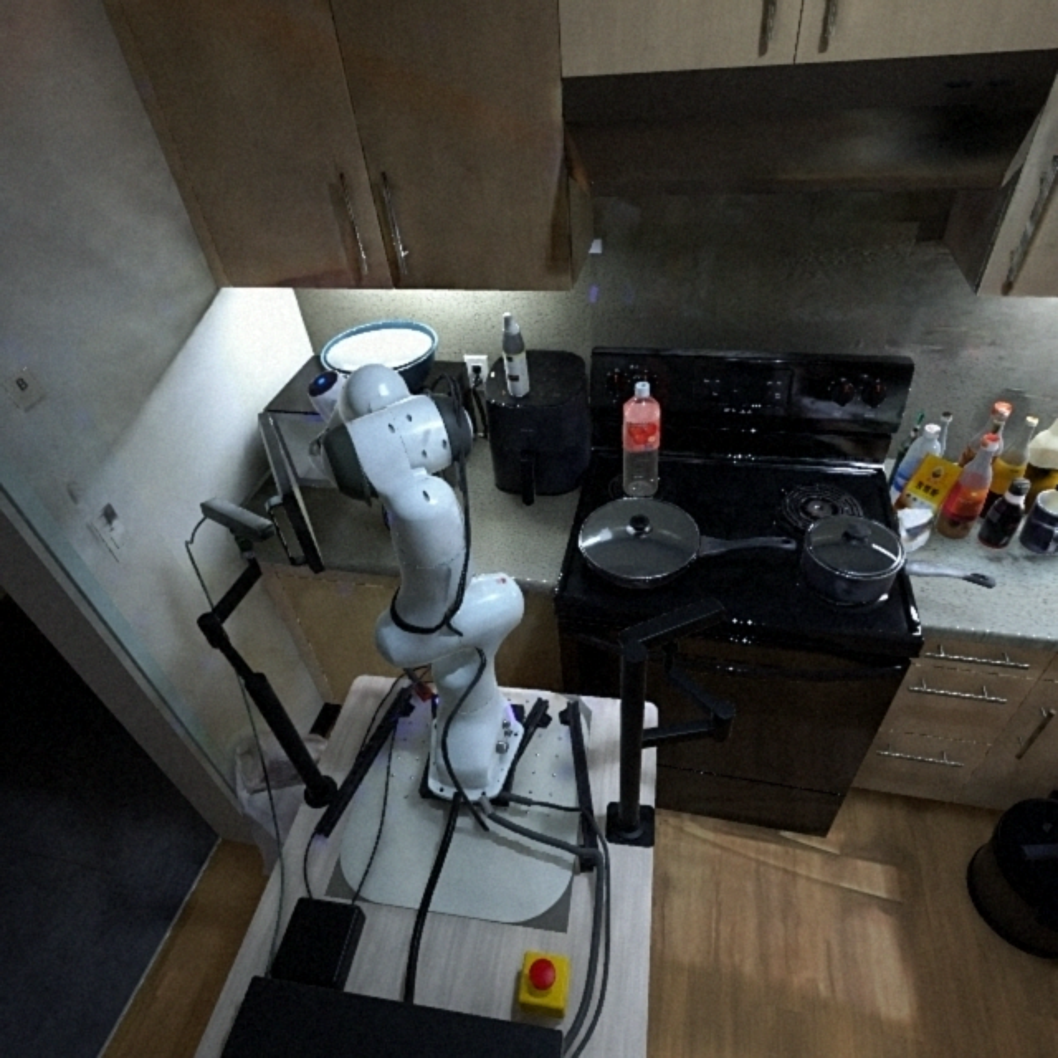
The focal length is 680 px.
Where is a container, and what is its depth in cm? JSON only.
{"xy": [516, 364], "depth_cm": 164.7}
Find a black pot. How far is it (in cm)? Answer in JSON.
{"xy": [824, 576], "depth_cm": 141.6}
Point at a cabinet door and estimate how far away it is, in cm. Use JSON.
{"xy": [313, 194], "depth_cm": 142.9}
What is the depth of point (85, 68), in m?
1.243
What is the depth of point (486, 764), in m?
1.245
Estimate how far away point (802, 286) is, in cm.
161.9
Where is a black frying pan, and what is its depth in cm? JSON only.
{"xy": [782, 543], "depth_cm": 146.3}
